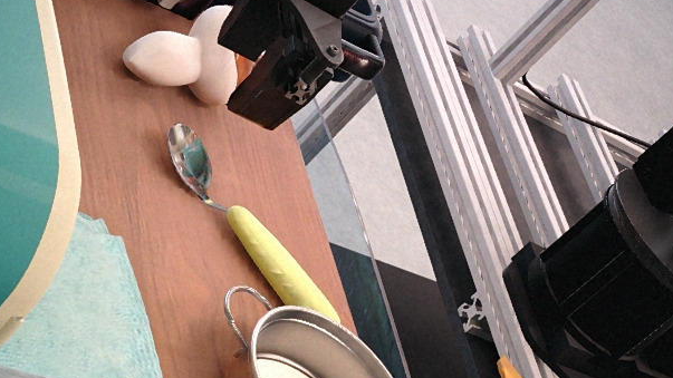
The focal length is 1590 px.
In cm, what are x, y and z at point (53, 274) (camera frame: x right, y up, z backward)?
(-9.1, -2.8, -51.2)

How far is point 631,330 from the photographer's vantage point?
956mm

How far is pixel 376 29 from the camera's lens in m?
1.025

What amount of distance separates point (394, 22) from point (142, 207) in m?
0.433

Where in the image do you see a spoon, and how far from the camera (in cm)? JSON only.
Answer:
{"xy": [256, 241], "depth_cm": 82.7}

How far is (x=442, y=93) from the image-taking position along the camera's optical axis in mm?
1133

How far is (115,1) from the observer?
0.922 m

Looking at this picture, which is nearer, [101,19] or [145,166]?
[145,166]

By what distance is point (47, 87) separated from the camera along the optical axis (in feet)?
1.736

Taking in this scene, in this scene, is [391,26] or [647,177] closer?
[647,177]

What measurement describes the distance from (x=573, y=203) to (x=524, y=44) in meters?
0.142

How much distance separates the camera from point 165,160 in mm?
846

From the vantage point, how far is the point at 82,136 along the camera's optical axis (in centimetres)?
81.0

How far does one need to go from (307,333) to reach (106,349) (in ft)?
0.408

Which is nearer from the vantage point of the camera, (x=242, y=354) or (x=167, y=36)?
(x=242, y=354)

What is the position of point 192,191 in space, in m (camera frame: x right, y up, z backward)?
(-0.076, -0.001, -0.838)

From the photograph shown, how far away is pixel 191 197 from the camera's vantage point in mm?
839

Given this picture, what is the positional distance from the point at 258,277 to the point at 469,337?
0.733 ft
